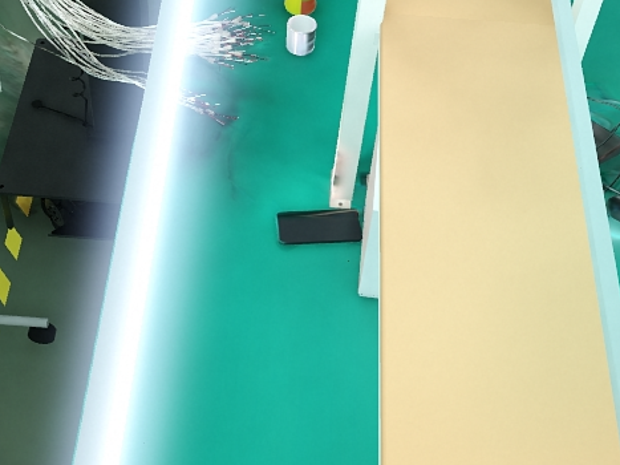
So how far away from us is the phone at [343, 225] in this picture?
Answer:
207 centimeters
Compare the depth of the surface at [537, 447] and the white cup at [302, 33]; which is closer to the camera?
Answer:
the surface at [537, 447]
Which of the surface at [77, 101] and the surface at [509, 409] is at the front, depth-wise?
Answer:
the surface at [509, 409]
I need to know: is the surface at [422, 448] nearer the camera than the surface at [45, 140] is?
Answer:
yes
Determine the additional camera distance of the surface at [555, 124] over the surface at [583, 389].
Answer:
29 centimeters
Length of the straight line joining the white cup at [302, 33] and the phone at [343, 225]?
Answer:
49 centimeters
